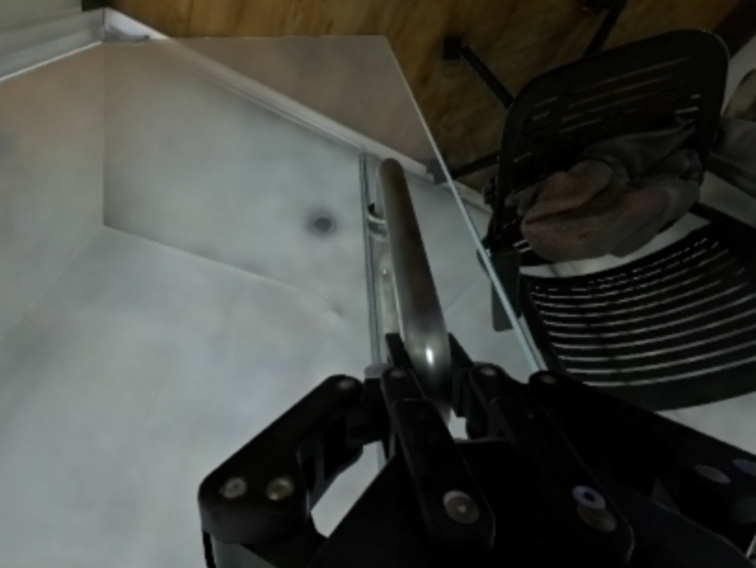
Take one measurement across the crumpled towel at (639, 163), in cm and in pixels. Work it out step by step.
Actual size ≈ 12.0 cm
Opposite edges: (637, 130), (641, 189)
Apparent size = sqrt((641 - 637)^2 + (189 - 130)^2) = 59 px
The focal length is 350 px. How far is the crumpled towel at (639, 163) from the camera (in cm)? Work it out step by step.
Distance = focal length * actual size / apparent size = 350 * 12.0 / 59 = 71.2 cm
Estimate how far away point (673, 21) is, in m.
0.997
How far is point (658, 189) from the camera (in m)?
0.716
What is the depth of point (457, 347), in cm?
14.9
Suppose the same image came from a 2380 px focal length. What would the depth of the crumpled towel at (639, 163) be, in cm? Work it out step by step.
Distance = focal length * actual size / apparent size = 2380 * 12.0 / 59 = 484.1 cm
